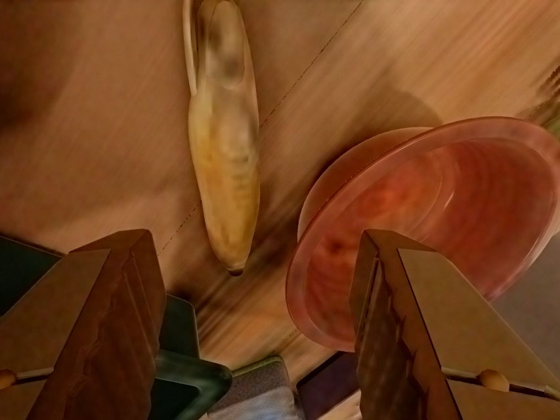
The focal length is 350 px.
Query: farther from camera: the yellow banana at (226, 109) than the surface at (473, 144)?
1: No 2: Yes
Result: 1
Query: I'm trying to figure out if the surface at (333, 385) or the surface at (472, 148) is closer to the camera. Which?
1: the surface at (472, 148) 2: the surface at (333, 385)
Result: 1
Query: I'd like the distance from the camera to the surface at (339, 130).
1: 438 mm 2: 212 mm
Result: 2
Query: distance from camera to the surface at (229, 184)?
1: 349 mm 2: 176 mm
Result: 2
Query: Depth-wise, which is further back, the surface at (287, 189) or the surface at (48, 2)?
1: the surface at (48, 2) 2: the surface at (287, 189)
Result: 2
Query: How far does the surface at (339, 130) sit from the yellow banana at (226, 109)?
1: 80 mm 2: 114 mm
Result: 1
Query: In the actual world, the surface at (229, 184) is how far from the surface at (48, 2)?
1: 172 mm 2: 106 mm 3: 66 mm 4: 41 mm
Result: 2
